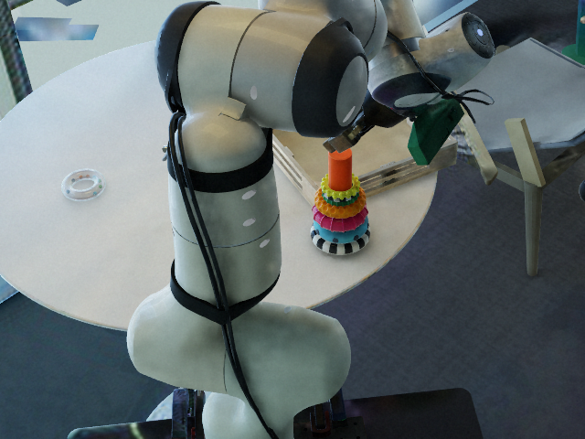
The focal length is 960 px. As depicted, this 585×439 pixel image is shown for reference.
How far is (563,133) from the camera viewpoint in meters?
2.814

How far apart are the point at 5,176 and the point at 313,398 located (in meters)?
1.043

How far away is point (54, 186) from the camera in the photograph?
1.834 metres

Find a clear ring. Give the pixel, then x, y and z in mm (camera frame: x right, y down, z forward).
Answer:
(92, 191), at (-373, -52, 1788)

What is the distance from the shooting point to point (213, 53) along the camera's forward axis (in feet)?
2.972

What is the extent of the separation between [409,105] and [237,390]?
1.575ft

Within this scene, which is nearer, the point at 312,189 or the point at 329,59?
the point at 329,59

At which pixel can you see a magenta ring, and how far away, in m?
(351, 224), 1.620 m

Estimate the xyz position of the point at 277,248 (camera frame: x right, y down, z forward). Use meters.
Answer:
(-0.015, 0.029, 0.972)

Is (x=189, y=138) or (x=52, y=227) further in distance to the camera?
(x=52, y=227)

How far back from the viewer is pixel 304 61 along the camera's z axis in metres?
0.873

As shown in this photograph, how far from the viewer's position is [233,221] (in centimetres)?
90.7

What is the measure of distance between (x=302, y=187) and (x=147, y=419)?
1.184 meters

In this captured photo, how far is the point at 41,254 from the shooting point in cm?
169.5

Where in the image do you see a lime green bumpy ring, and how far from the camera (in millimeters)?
(336, 193), 1593 millimeters

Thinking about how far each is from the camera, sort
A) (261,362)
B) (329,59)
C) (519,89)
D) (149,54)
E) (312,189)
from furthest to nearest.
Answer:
1. (519,89)
2. (149,54)
3. (312,189)
4. (261,362)
5. (329,59)

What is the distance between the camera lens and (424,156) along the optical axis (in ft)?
4.606

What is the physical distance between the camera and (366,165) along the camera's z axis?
1839 millimetres

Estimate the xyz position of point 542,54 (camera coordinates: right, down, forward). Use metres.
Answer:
(0.854, -0.563, 3.265)

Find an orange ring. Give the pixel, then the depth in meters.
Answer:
(325,210), 1.613 meters

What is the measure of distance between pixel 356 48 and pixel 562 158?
2.174 meters
